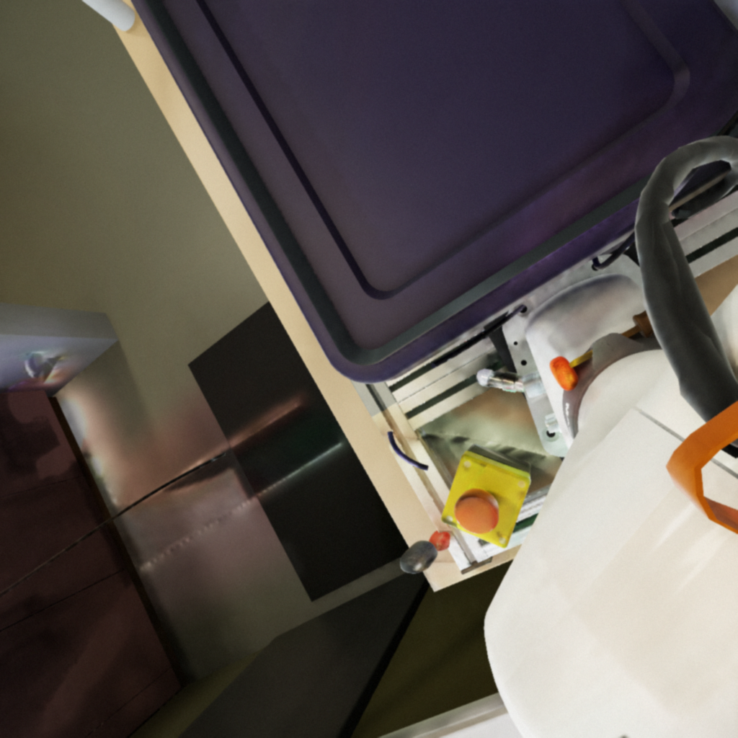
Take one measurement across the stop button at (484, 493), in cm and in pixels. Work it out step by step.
True span ≈ 7.1 cm
Endpoints: (452, 482), (521, 507)
Span in the image = √((521 - 452)² + (507 - 482)²) = 73 px
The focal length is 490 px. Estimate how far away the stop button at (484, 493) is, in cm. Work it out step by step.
Depth = focal length × true span / span in the image = 490 × 7.1 / 73 = 47.7 cm
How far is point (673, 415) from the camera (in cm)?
16.1
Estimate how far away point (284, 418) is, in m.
1.585
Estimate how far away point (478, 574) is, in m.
1.049
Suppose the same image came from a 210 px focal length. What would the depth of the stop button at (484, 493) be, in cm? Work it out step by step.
Depth = focal length × true span / span in the image = 210 × 7.1 / 73 = 20.4 cm
